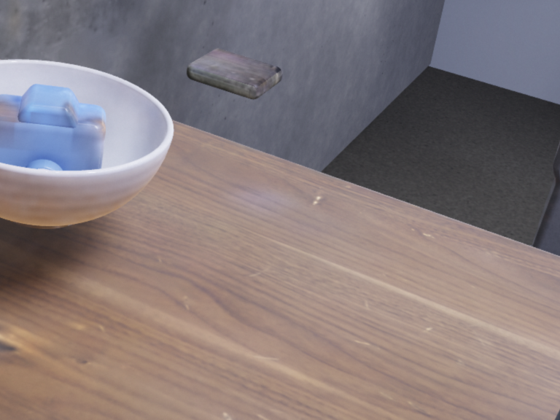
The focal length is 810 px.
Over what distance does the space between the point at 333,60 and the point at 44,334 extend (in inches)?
71.98

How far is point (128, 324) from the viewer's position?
460mm

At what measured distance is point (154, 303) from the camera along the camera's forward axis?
18.80 inches

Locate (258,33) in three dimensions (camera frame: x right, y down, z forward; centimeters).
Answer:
(-4.5, -37.0, 170.0)

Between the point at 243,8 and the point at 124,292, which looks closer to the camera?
the point at 124,292

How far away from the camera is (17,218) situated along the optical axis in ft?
1.436

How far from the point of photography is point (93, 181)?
421 millimetres

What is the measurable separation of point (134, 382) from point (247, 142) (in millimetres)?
1437

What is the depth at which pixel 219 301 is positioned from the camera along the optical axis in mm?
487

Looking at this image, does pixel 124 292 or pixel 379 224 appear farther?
pixel 379 224

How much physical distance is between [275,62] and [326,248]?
1.331 metres

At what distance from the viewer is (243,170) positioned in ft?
2.047

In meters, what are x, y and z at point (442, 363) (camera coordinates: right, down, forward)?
(0.093, 0.088, 0.467)

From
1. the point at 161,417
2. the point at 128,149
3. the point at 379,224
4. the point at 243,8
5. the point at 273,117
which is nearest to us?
the point at 161,417

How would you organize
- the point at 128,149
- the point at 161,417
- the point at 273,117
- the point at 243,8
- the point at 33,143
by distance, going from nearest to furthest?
1. the point at 161,417
2. the point at 33,143
3. the point at 128,149
4. the point at 243,8
5. the point at 273,117

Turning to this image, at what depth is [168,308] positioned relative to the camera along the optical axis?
476 millimetres

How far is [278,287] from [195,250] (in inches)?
2.43

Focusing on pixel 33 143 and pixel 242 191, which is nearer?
pixel 33 143

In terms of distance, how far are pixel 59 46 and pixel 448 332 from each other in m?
0.811

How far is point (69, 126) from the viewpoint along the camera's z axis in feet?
1.500

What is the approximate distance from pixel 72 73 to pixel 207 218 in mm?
131

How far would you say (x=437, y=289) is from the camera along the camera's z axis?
0.528 m

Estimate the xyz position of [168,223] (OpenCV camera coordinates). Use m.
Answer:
(-0.076, 0.009, 0.550)
